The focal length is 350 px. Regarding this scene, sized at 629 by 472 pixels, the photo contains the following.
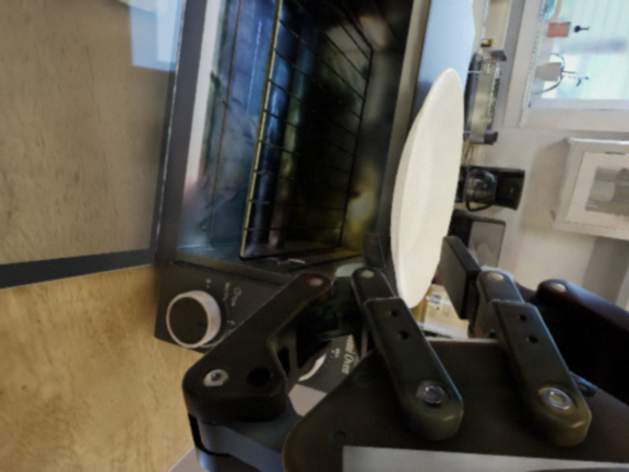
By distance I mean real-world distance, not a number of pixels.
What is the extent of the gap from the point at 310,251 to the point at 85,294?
0.20 metres

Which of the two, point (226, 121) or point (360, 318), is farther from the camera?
point (226, 121)

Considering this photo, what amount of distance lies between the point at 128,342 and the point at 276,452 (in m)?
0.29

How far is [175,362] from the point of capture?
372mm

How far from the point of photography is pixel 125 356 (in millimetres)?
320

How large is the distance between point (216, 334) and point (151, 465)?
0.19m

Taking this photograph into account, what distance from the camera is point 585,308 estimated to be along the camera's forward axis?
0.336 feet

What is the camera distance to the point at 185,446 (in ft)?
1.34

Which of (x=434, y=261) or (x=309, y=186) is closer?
(x=434, y=261)

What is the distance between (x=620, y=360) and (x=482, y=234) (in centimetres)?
195.4

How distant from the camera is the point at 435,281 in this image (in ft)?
5.21

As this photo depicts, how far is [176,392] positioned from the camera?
15.00 inches

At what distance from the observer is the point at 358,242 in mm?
454

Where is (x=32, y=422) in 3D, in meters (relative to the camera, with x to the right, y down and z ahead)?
(-0.200, 0.133, 0.265)

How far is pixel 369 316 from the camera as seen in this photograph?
97 mm

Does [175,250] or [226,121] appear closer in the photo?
[175,250]

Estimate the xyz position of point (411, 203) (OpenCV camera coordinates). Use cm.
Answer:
(7.2, -2.4, 25.9)
